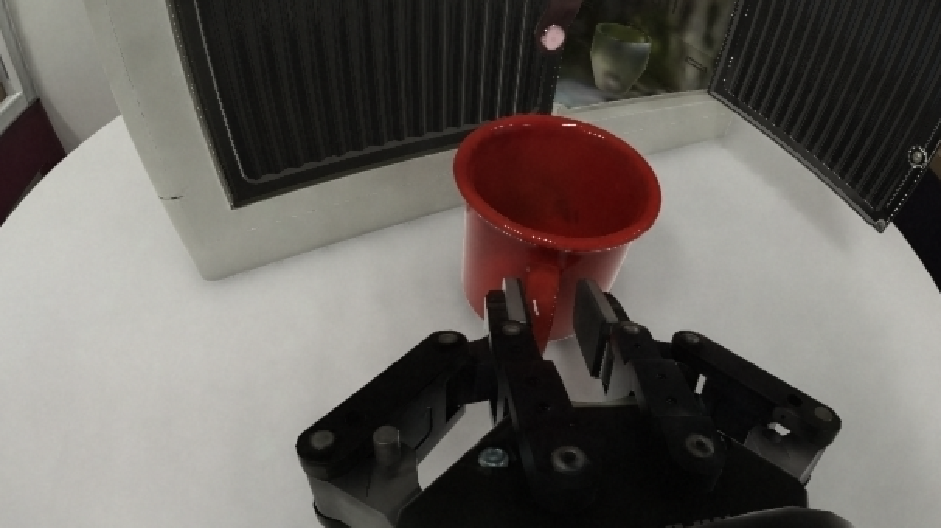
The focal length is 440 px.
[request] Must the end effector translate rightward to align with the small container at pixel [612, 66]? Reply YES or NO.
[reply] YES
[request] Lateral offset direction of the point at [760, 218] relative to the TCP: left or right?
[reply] right
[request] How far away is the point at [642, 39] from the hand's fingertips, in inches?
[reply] 13.2 inches
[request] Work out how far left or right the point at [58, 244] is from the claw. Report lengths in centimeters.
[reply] left by 35.4 centimeters
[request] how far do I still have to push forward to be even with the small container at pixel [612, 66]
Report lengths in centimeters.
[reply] 24.6 centimeters
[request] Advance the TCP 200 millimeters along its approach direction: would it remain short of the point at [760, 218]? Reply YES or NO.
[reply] NO
